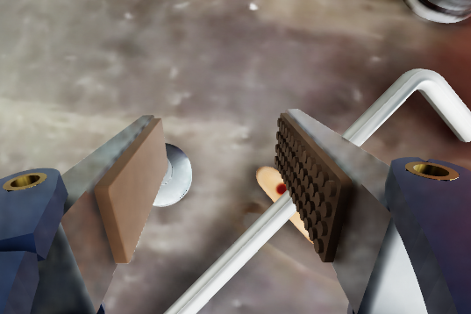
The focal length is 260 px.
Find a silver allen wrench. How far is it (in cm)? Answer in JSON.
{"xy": [208, 283], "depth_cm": 12.2}
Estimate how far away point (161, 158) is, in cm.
9.4
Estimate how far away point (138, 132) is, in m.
0.08
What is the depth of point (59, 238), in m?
0.04
